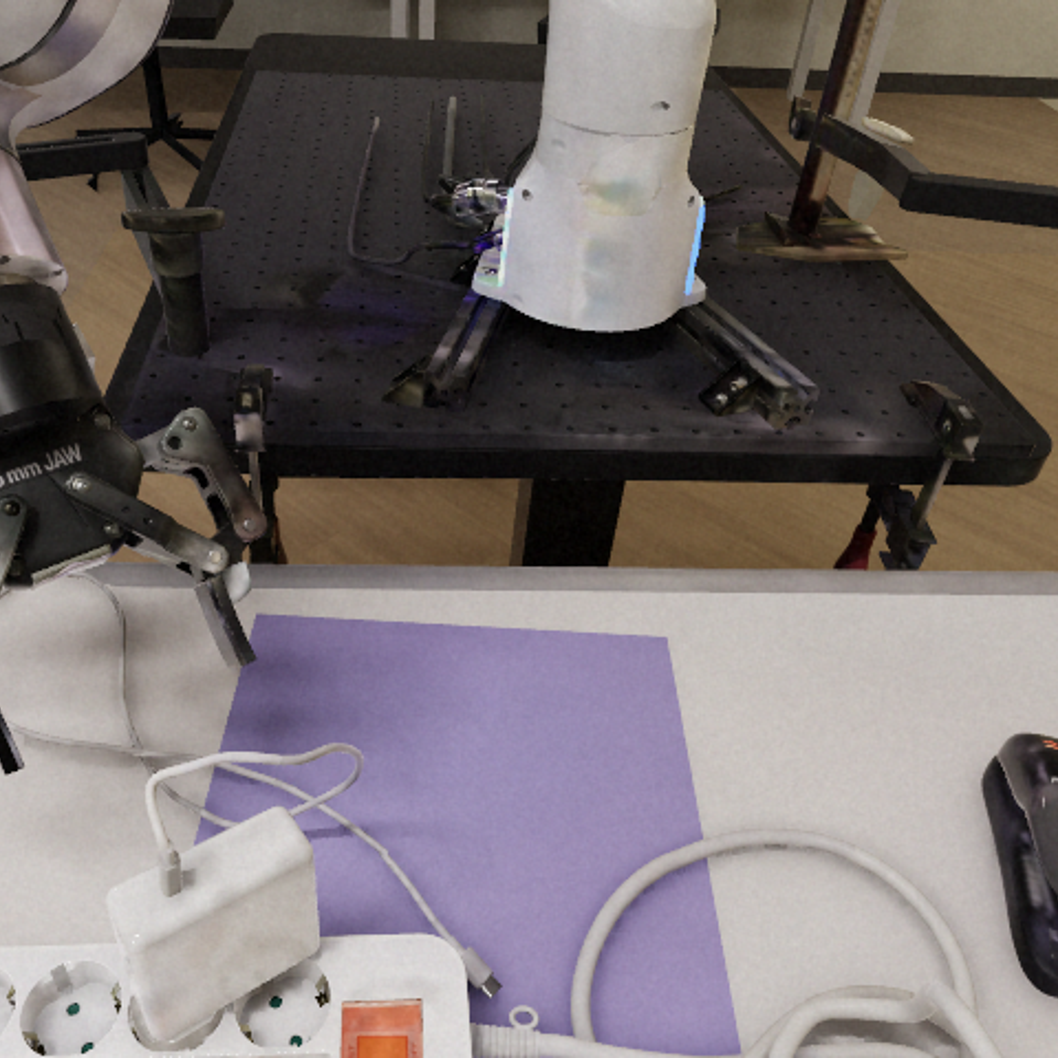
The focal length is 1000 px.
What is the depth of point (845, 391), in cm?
76.5
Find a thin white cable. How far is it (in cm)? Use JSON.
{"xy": [486, 979], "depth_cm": 45.0}
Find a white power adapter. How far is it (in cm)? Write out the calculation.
Pixel: (232, 915)
Edges: (128, 980), (314, 887)
Apparent size = sqrt((314 - 128)^2 + (980 - 887)^2) = 208 px
True size ≈ 7.4 cm
Depth = focal length * true size / apparent size = 1000 * 7.4 / 208 = 35.6 cm
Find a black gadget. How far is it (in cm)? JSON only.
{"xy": [1032, 803], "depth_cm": 48.1}
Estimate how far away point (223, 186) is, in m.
1.03
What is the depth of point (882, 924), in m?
0.48
